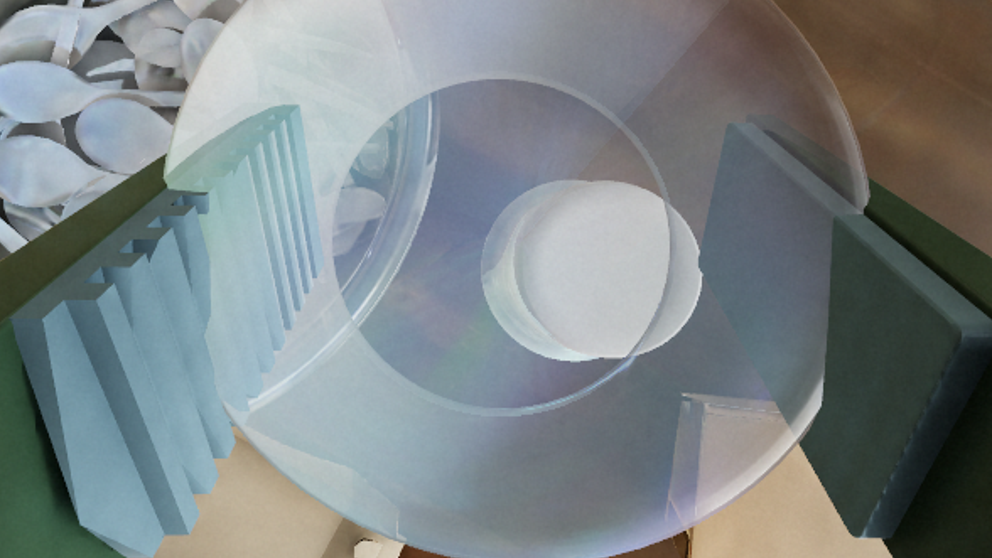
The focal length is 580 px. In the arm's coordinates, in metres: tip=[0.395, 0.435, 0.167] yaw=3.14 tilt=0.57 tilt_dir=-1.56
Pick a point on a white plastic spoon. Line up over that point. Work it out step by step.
White plastic spoon: at (32, 182)
Going straight down, the gripper lands at: (502, 251)
Offset right in the image ~ -0.265 m
Offset up in the image ~ 0.038 m
Image right, in the arm's axes = (cos(yaw), sin(yaw)) = (cos(3.14), sin(3.14)) = (-1.000, 0.002)
Image up, in the arm's axes = (-sin(yaw), cos(yaw)) = (-0.002, -1.000)
Move = offset right * image right + offset up * image up = -0.265 * (-1.000, 0.002) + 0.038 * (-0.002, -1.000) = (0.265, -0.039) m
Goal = tip + move = (0.395, 0.435) + (0.265, -0.039) = (0.660, 0.396) m
Length of the move = sqrt(0.265**2 + (-0.039)**2) = 0.268 m
Lined up before the move (within 0.02 m)? 0.268 >= 0.02, so no
